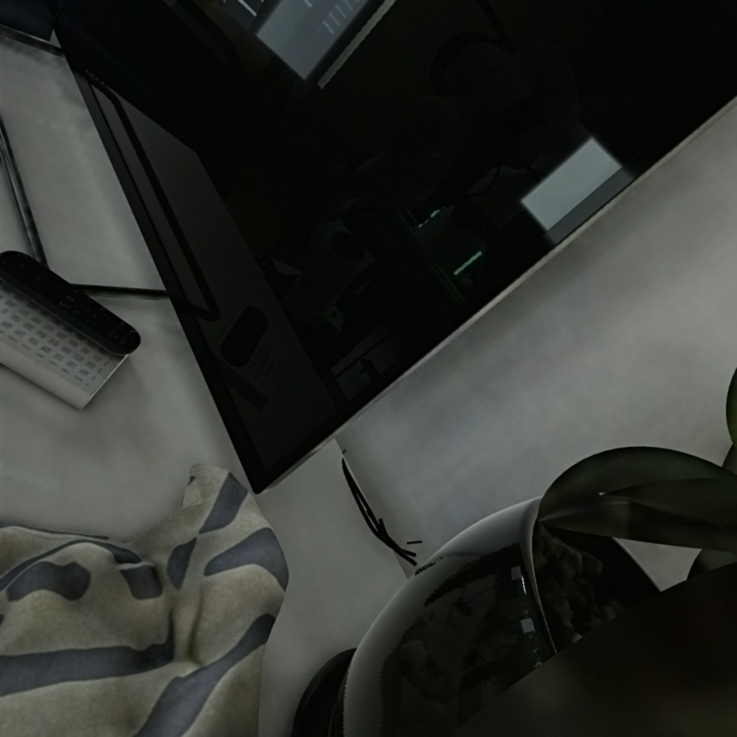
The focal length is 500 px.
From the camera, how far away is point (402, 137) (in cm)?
37.1

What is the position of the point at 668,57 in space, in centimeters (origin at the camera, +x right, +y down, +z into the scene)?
(16.6, -17.2, 27.8)

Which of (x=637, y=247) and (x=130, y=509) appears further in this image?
(x=637, y=247)

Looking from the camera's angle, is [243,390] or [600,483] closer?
[600,483]

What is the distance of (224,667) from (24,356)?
26.8 cm

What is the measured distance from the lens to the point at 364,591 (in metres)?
0.49

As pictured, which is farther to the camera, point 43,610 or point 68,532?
point 68,532

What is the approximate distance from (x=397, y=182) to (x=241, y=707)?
13.68 inches

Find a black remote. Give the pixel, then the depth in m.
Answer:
(59,294), 0.417 m

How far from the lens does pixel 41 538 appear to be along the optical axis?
12.74 inches

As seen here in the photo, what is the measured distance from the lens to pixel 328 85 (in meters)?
0.41

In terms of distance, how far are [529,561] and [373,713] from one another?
123 mm

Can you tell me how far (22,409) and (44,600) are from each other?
6.00 inches

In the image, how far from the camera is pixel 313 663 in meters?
0.41

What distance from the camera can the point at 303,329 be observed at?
41.1 cm

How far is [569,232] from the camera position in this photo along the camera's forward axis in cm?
29.9

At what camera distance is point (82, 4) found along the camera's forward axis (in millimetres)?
663

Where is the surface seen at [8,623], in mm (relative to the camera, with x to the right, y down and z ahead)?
(-196, 139, 275)
